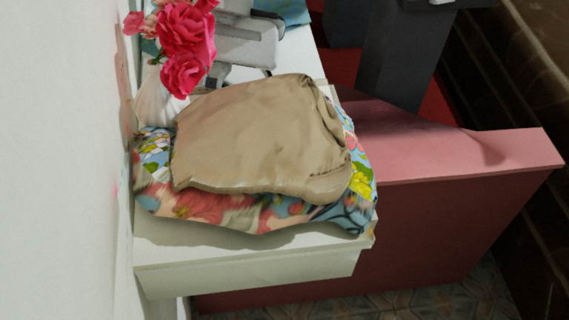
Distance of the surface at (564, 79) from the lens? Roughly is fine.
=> 118 cm
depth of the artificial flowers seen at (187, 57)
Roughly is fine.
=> 61 cm
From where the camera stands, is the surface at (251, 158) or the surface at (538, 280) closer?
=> the surface at (251, 158)
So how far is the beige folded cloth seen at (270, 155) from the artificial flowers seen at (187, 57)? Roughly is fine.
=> 16 cm
